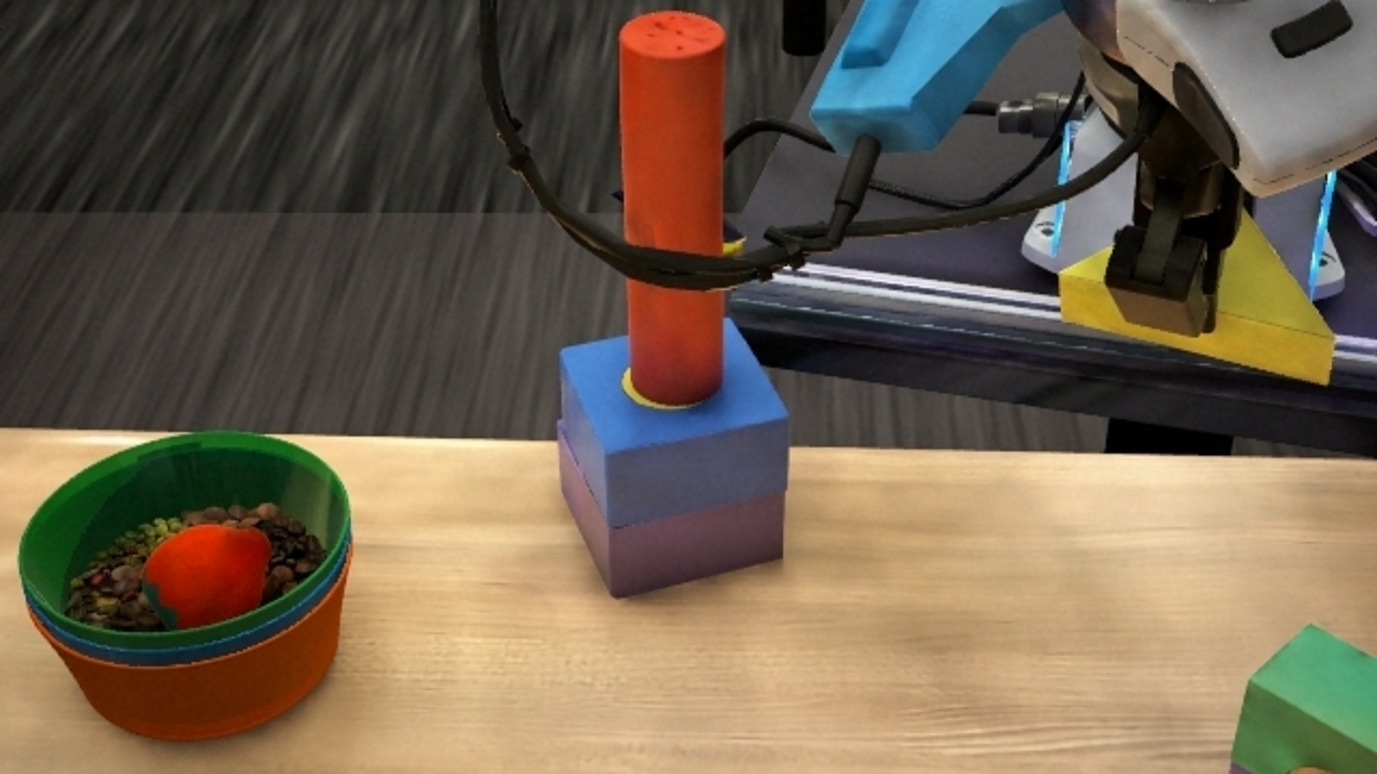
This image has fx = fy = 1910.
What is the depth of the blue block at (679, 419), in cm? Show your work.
Real size ≈ 8.9 cm
Edge pixels: (570, 441), (780, 399)
Size in the image = √((780 − 570)² + (441 − 399)²) = 214 px
Distance = focal length × real size / size in the image = 1910 × 8.9 / 214 = 79.4 cm
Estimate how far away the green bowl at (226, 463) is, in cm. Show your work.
Real size ≈ 12.1 cm
Edge pixels: (22, 581), (348, 499)
Size in the image = √((348 − 22)² + (581 − 499)²) = 336 px
Distance = focal length × real size / size in the image = 1910 × 12.1 / 336 = 68.8 cm
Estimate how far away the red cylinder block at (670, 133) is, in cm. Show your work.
Real size ≈ 3.6 cm
Edge pixels: (622, 133), (722, 133)
Size in the image = 722 − 622 = 100 px
Distance = focal length × real size / size in the image = 1910 × 3.6 / 100 = 68.8 cm
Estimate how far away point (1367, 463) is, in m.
0.834
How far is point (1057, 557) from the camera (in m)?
0.786
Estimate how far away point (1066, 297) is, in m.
0.738
